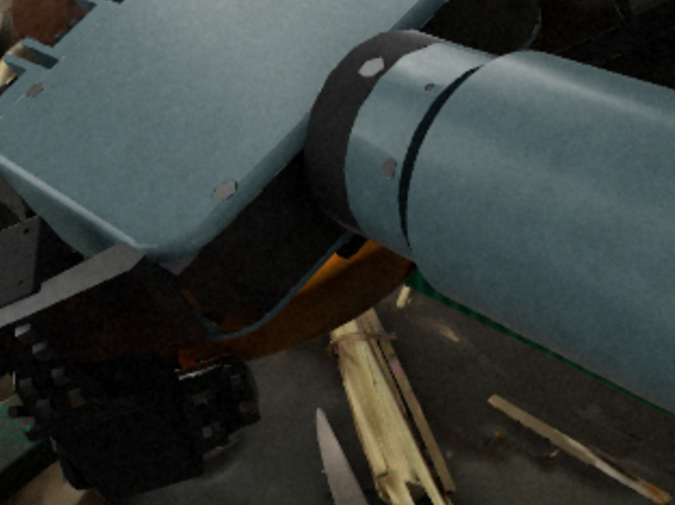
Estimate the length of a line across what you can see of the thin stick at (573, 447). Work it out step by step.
Actual size ≈ 8.9 cm
Edge pixels: (487, 399), (669, 502)
Size in the image = sqrt((669 - 487)^2 + (502 - 399)^2) = 209 px
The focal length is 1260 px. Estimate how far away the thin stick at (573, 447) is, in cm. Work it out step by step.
Depth = focal length * actual size / size in the image = 1260 * 8.9 / 209 = 53.7 cm
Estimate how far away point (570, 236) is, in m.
0.191
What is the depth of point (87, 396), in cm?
25.4
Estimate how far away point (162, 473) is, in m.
0.284
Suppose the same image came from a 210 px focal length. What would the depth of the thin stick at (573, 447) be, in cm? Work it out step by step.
Depth = focal length * actual size / size in the image = 210 * 8.9 / 209 = 8.9 cm
